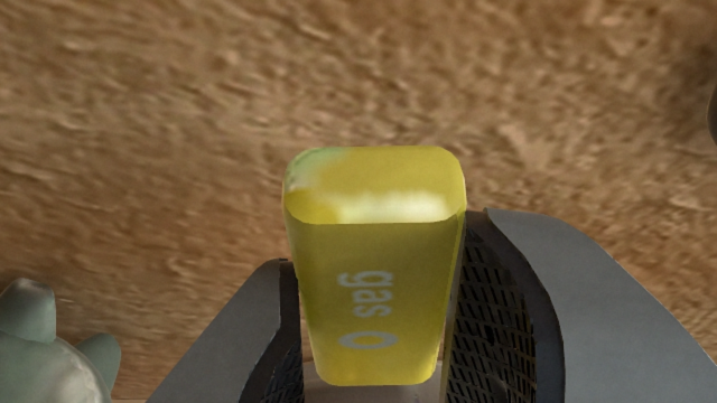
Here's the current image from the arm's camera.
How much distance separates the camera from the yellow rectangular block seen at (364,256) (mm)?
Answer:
93 mm
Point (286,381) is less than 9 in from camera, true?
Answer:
Yes
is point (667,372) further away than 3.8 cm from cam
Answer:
Yes
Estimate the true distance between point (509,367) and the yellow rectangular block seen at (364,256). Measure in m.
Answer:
0.021 m
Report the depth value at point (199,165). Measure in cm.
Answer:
15.8 cm
